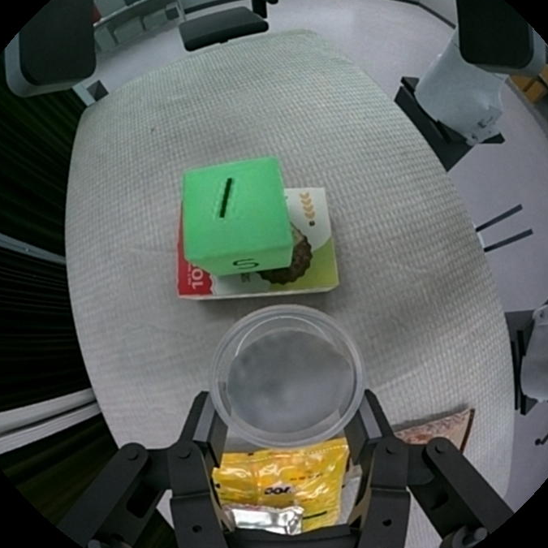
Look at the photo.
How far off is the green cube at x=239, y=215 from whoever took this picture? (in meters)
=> 0.148 m
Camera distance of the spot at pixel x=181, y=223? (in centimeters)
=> 22.3 cm
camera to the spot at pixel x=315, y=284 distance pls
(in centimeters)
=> 20.8 cm
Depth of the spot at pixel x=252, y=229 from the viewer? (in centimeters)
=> 14.6 cm
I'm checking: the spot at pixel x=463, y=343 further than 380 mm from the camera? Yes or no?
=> no
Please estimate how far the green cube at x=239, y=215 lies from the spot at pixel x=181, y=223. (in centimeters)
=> 10.4 cm
